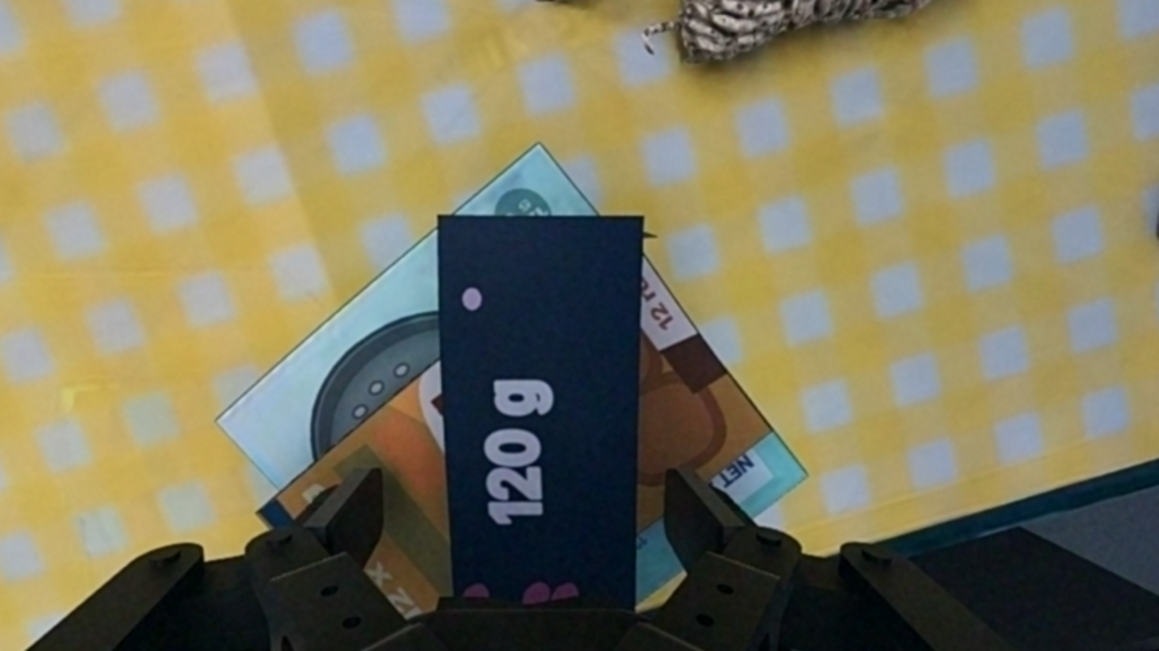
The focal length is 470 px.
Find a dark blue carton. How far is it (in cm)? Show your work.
Position in the image: (546, 448)
Edge pixels: (442, 412), (638, 414)
Size in the image = √((638 - 442)² + (414 - 412)²) = 196 px
True size ≈ 4.8 cm
Depth = focal length × true size / size in the image = 470 × 4.8 / 196 = 11.5 cm
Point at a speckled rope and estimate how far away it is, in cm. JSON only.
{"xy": [722, 0], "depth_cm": 21.6}
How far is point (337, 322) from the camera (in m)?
0.17
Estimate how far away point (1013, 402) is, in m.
0.28
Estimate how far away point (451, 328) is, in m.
0.11
